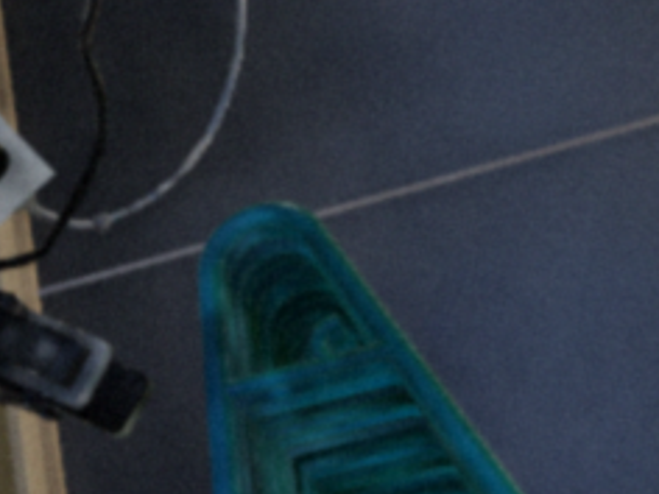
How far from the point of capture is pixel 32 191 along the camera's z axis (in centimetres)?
46.9

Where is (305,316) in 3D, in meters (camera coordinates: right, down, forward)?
(-0.009, 0.027, 0.376)

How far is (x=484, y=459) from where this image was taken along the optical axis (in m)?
0.258

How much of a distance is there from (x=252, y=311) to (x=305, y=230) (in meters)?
0.048

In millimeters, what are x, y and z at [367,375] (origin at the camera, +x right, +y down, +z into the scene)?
(11, 39, 293)

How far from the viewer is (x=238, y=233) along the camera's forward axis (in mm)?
320

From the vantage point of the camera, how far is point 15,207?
0.467 metres

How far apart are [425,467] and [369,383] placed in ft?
0.278

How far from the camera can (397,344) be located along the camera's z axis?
0.282m

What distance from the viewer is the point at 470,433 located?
0.263 m

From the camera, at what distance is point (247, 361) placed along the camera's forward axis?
0.318m

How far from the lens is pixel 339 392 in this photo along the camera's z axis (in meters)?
0.302

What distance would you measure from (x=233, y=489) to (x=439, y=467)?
12.4cm

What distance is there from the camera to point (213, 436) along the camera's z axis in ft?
0.932

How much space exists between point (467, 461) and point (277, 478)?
8.4cm

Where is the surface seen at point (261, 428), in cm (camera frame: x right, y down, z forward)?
(-2.2, 5.8, 31.4)
